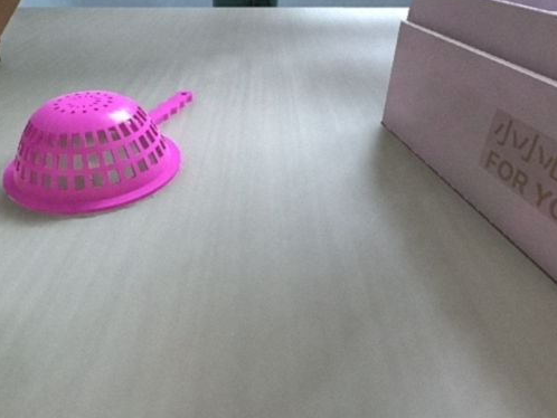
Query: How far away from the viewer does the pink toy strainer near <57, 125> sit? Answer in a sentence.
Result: The pink toy strainer near <57, 125> lies at roughly 15.3 centimetres from the camera.
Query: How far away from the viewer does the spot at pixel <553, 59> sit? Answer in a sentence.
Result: The spot at pixel <553, 59> lies at roughly 13.4 centimetres from the camera.
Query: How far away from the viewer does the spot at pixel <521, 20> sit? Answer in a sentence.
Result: The spot at pixel <521, 20> lies at roughly 14.2 centimetres from the camera.
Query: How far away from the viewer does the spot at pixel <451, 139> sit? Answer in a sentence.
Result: The spot at pixel <451, 139> lies at roughly 18.0 centimetres from the camera.
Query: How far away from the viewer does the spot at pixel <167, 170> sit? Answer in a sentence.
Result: The spot at pixel <167, 170> lies at roughly 17.9 centimetres from the camera.
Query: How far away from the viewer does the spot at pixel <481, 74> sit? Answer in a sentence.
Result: The spot at pixel <481, 74> lies at roughly 15.9 centimetres from the camera.
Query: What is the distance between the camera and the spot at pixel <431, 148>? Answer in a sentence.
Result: Seen from the camera, the spot at pixel <431, 148> lies at a depth of 19.4 centimetres.
